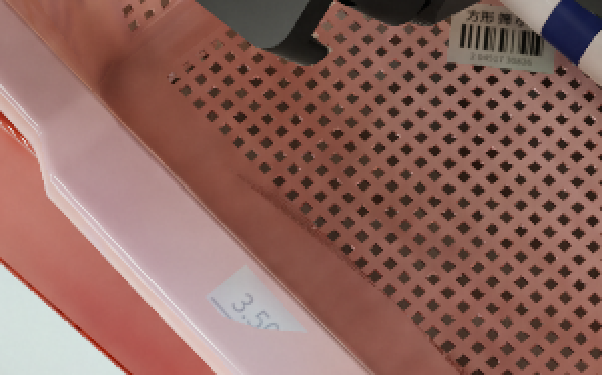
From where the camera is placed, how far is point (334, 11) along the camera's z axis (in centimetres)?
56.7

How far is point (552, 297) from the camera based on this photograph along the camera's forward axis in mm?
530

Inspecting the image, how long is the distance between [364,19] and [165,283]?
5.94 inches

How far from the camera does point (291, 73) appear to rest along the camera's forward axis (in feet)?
1.831

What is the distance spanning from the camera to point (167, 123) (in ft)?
1.807

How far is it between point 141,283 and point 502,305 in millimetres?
122

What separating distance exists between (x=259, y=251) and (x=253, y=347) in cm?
10.7

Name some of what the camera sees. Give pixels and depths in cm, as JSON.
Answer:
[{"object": "pink basket", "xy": [247, 301], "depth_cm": 43.3}]

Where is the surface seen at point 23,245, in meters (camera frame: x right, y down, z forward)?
(-0.073, 0.015, 0.571)

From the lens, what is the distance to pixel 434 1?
406mm

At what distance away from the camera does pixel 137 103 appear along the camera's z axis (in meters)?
0.553

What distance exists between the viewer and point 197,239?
1.444 ft

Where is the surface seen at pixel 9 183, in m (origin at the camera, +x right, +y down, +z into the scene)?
(-0.076, -0.001, 0.567)

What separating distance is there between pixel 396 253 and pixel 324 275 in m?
0.019

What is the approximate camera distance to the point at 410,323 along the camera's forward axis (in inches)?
20.74
